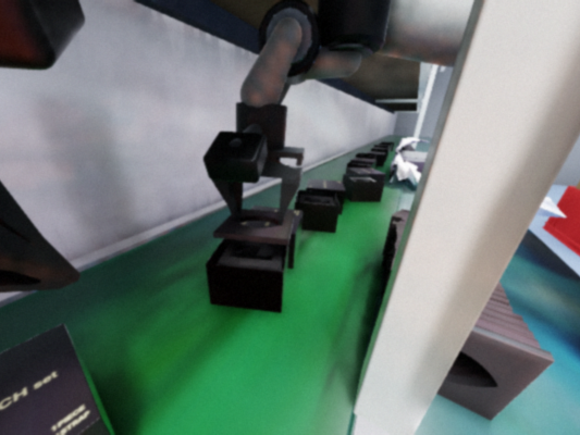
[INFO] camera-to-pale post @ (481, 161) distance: 99 mm.
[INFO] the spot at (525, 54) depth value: 84 mm.
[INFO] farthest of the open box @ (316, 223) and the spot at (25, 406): The open box @ (316, 223).
